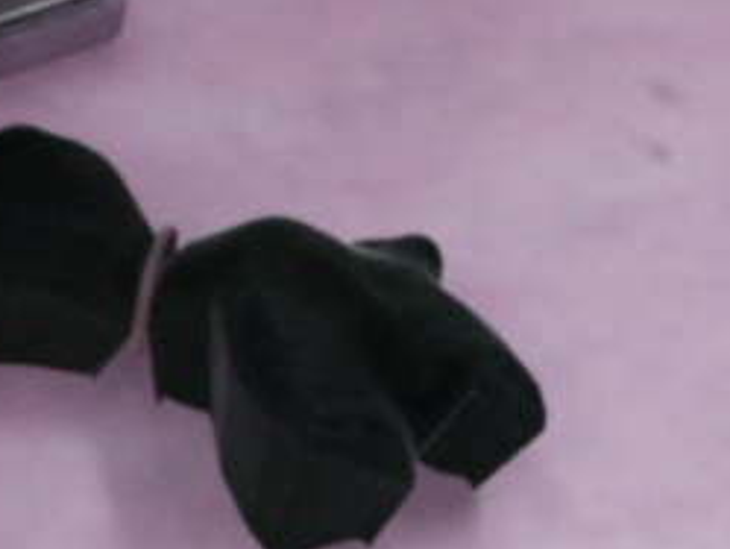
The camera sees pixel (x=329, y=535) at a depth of 53 centimetres.
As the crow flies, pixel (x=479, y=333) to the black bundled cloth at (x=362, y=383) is 4 centimetres.
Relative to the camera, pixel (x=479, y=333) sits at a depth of 54 centimetres.
